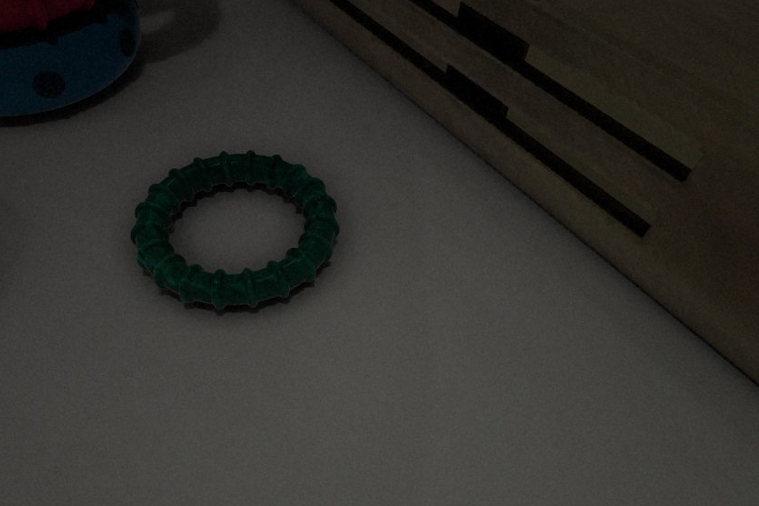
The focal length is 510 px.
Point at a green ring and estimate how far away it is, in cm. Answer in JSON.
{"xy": [157, 226], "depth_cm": 15.1}
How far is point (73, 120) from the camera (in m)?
0.197
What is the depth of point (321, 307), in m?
0.149
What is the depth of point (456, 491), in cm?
11.9
